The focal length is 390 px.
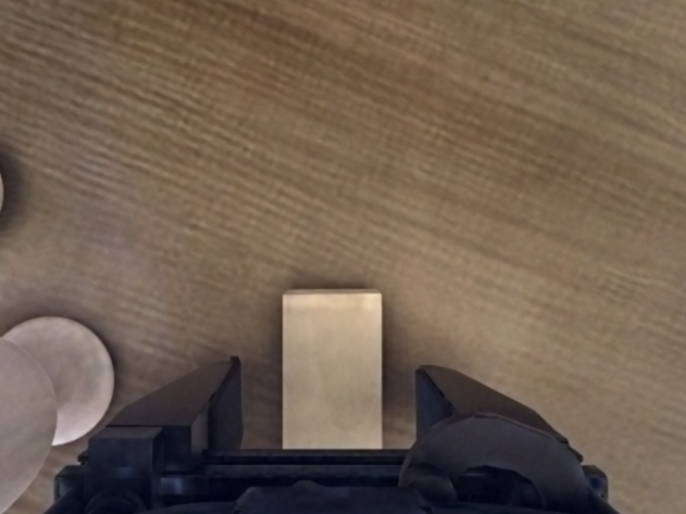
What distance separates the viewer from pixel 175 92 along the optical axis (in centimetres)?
12.9

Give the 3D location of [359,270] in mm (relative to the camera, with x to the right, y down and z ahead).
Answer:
(5, 4, 133)

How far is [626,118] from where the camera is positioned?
0.136 m

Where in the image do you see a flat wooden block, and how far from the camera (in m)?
[327, 381], 0.118 m

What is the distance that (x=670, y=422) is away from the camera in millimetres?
138

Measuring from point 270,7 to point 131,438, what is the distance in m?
0.132

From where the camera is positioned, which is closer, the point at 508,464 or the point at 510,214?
the point at 508,464

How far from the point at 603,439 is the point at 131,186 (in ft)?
0.588

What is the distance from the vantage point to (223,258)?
131 mm

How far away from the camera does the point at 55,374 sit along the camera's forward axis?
0.383 ft

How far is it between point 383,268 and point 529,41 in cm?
9.0

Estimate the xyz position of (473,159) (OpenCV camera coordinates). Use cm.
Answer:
(4.3, -3.3, 13.4)

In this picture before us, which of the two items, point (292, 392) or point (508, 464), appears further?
point (292, 392)

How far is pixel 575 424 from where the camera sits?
137mm

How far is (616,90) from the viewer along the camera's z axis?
0.135m

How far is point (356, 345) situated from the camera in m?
0.118

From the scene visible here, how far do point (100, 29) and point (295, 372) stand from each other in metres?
0.130
